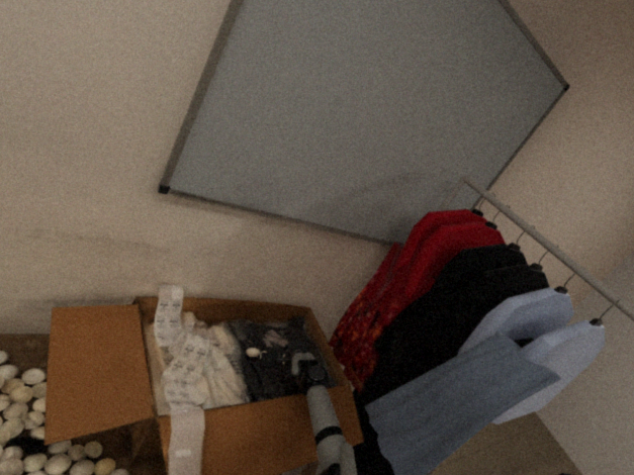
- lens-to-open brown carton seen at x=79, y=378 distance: 93 centimetres
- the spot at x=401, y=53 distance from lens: 98 centimetres
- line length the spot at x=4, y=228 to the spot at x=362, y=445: 120 centimetres
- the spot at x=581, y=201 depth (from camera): 191 centimetres
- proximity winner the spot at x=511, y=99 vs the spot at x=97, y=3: the spot at x=97, y=3
